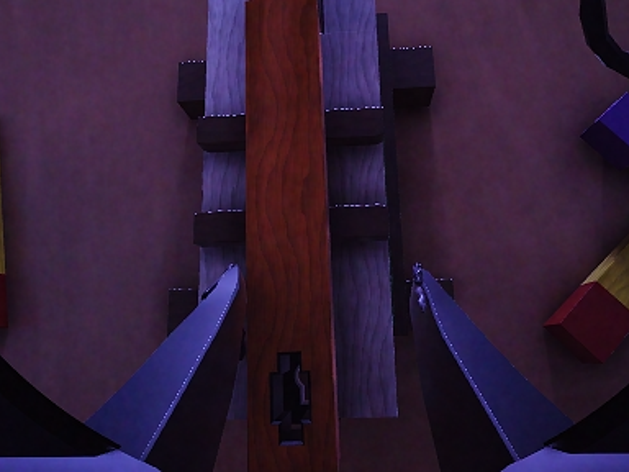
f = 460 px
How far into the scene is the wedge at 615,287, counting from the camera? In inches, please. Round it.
9 in or so.
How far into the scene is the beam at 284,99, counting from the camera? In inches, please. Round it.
6 in or so.
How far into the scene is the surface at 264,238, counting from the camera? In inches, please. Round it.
6 in or so.
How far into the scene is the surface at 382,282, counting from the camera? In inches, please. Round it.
7 in or so.
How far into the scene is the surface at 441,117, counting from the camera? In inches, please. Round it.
10 in or so.
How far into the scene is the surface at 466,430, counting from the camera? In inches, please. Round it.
3 in or so.
